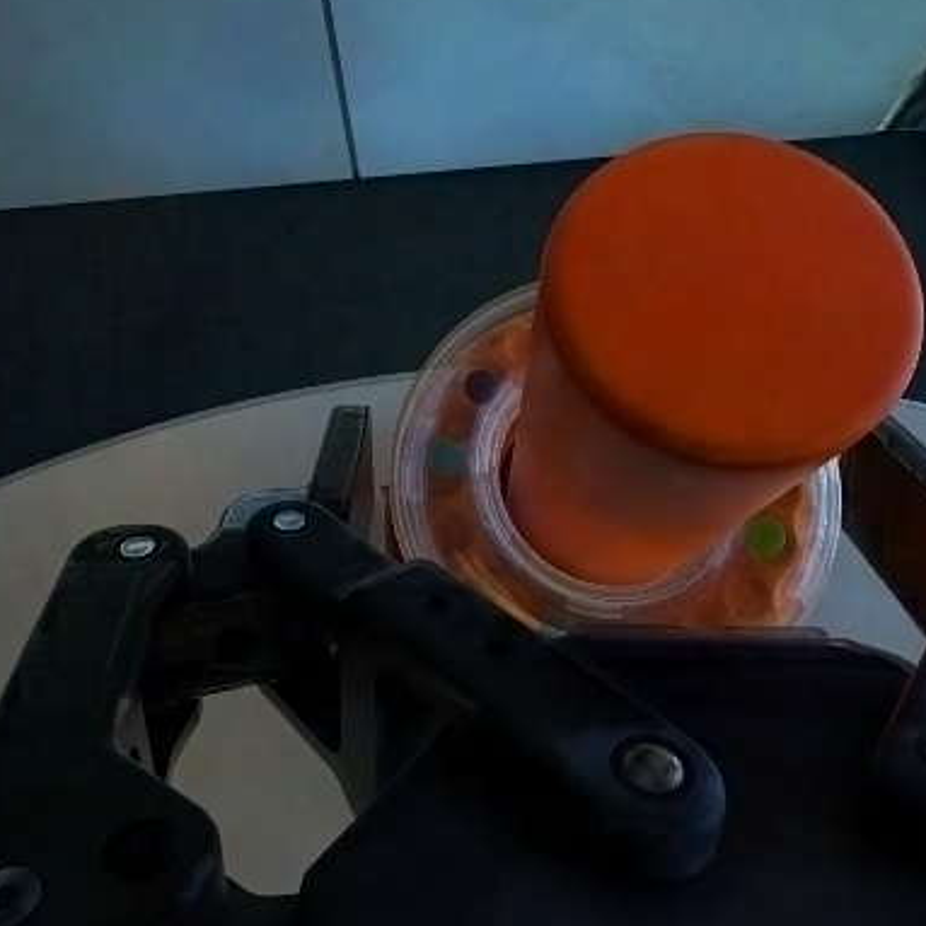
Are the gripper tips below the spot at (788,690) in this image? No.
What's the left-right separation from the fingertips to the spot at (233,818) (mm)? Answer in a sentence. Centering the tool tip on the spot at (233,818) calls for a sideways translation of 89 millimetres left.
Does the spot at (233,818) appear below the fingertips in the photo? Yes.
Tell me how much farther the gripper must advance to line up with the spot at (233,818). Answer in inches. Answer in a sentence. The axial distance from the jaws to the spot at (233,818) is 0.9 inches.
